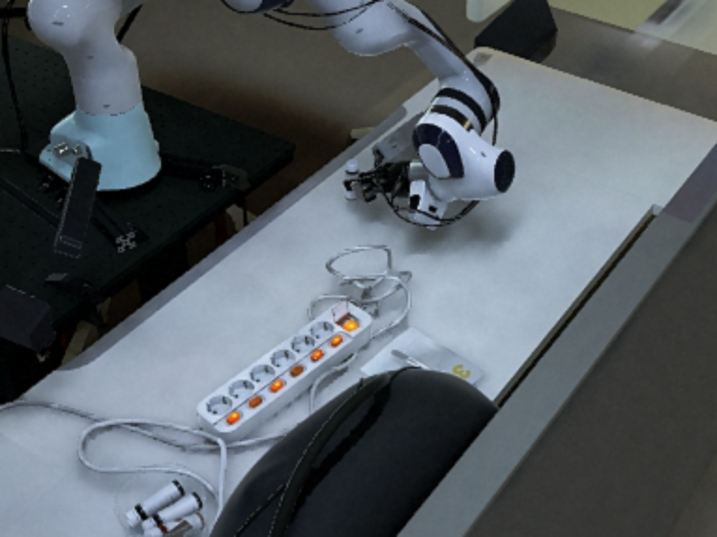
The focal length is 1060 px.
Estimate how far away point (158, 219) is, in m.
1.879
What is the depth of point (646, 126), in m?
2.230
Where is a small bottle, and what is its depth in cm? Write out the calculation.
Position in the image: (176, 491)
Edge pixels: (136, 516), (181, 486)
Span in the image = √((181 − 136)² + (516 − 486)²) = 54 px
Physical span ≈ 6.8 cm
Distance = focal length × physical span ÷ span in the image = 1060 × 6.8 ÷ 54 = 133.5 cm
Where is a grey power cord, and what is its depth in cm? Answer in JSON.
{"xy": [182, 444], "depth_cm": 150.9}
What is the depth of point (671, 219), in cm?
130.8
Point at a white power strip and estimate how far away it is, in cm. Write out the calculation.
Position in the image: (259, 401)
Edge pixels: (205, 432), (368, 309)
Span in the image = √((368 − 205)² + (432 − 309)²) = 204 px
Physical span ≈ 32.5 cm
Distance = focal length × physical span ÷ span in the image = 1060 × 32.5 ÷ 204 = 168.9 cm
